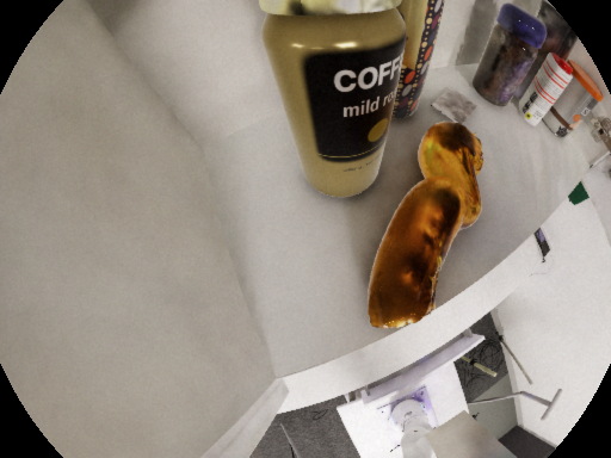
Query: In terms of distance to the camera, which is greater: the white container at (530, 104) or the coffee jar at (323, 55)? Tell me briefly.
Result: It would be the white container.
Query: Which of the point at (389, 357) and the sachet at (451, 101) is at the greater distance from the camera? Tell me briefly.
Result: The point at (389, 357) sits farther back.
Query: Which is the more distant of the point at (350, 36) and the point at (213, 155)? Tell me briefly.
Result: The point at (213, 155), it's more distant.
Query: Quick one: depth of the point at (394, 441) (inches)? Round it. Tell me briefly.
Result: About 28 inches.
